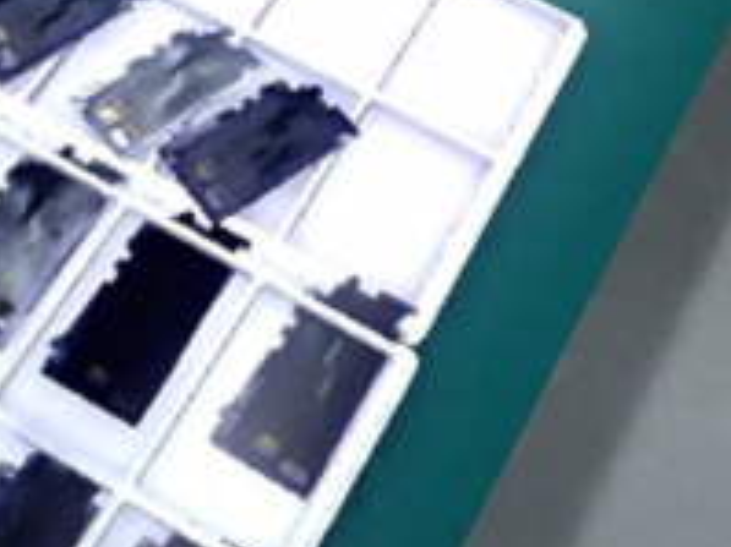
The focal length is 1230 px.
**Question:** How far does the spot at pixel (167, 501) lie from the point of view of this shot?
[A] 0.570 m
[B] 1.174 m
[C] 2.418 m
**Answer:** [A] 0.570 m

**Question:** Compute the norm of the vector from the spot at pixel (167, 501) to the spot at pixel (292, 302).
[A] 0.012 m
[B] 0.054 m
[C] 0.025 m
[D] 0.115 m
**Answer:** [D] 0.115 m

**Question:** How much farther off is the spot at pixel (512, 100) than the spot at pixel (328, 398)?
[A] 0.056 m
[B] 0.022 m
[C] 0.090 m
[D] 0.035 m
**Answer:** [C] 0.090 m

